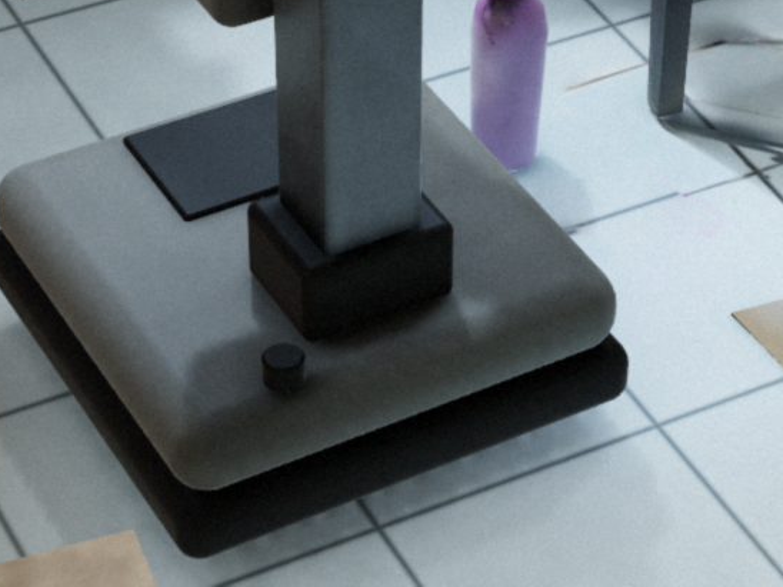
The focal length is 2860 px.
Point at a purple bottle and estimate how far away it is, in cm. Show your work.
Position in the image: (495, 99)
Edge pixels: (470, 79), (544, 79)
Span in pixels = 544 - 470 = 74 px
Physical span: about 8.1 cm
Distance from the camera = focal length * physical span / span in pixels = 2860 * 8.1 / 74 = 313.1 cm
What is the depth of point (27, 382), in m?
2.904
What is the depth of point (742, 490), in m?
2.828
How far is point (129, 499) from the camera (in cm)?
277.9
